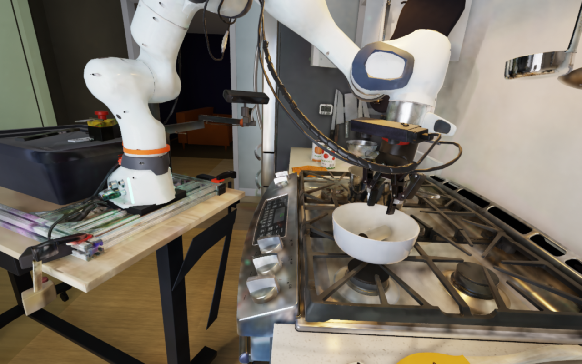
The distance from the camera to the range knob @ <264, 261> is 538mm.
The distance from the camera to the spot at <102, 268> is 577mm.
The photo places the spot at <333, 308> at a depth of 425mm.
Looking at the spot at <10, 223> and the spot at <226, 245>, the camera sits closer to the spot at <10, 223>.
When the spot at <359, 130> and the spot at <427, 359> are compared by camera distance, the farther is the spot at <359, 130>.
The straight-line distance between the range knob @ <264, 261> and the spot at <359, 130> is 321mm.
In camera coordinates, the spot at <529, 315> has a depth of 426mm.
